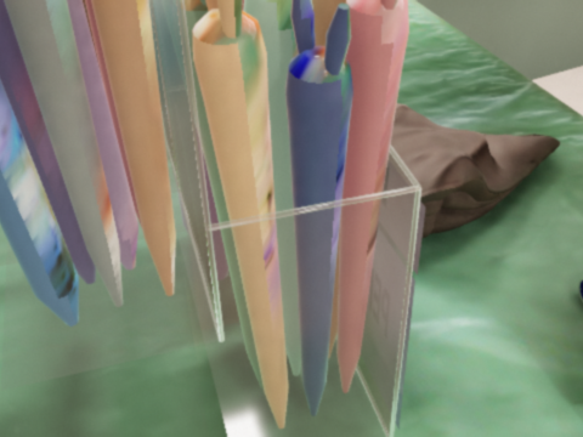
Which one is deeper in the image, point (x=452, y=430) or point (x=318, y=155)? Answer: point (x=452, y=430)
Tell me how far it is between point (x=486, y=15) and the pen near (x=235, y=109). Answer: 50.6 in
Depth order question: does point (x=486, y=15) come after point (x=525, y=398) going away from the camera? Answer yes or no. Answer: yes
